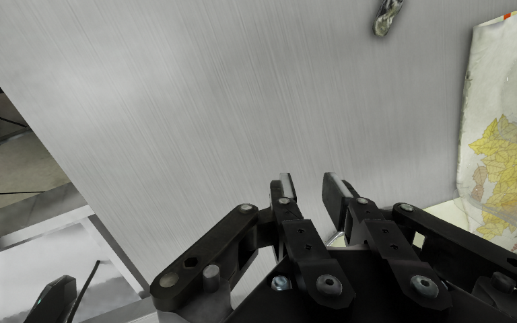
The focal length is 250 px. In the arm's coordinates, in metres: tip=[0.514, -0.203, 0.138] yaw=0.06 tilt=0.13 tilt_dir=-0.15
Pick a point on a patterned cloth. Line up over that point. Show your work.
Patterned cloth: pixel (493, 42)
Going straight down, the gripper lands at: (266, 125)
Gap right in the picture ≈ 0.260 m
Gap up in the picture ≈ 0.097 m
Picture right, in the arm's axes = (cos(yaw), sin(yaw)) = (cos(0.06), sin(0.06)) = (0.998, 0.060)
Picture up, in the arm's axes = (-sin(yaw), cos(yaw)) = (-0.060, 0.998)
Move = gap right * picture right + gap up * picture up = 0.260 * (0.998, 0.060) + 0.097 * (-0.060, 0.998) = (0.254, 0.112) m
Target = tip + move = (0.514, -0.203) + (0.254, 0.112) = (0.768, -0.091) m
Distance to move = sqrt(0.254^2 + 0.112^2) = 0.278 m
Lined up before the move (within 0.02 m)? 0.278 >= 0.02, so no
